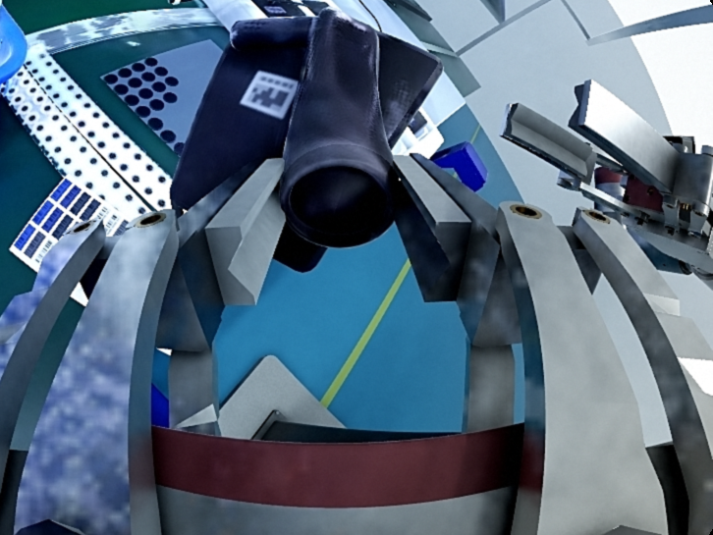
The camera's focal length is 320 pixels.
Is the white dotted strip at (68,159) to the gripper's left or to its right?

left

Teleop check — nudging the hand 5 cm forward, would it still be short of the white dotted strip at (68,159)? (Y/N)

Y.

